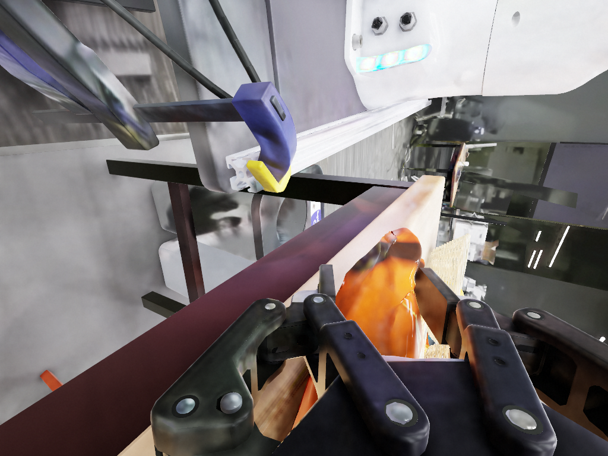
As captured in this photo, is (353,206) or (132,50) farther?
(132,50)

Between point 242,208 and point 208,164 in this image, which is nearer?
point 208,164

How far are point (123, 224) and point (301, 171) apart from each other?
655 millimetres

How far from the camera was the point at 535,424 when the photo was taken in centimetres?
6.2

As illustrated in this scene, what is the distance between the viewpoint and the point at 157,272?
120.2 cm

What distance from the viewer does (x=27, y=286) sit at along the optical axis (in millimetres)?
852

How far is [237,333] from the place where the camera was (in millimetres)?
97

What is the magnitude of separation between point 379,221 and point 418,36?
0.644 ft

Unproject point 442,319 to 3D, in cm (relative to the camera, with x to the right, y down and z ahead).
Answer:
(5.9, 3.9, 12.9)

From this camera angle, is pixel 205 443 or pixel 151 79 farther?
pixel 151 79

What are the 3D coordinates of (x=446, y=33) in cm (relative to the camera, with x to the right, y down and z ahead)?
(14.5, -19.9, 30.7)

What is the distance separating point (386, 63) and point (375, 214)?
6.86 inches

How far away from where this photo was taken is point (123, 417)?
0.134 meters

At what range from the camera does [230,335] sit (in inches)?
3.77

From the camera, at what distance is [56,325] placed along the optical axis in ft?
3.050

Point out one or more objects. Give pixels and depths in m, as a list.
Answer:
- cable [171,56]: 0.172 m

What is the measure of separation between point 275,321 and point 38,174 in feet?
3.419

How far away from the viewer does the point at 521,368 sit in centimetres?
7.7
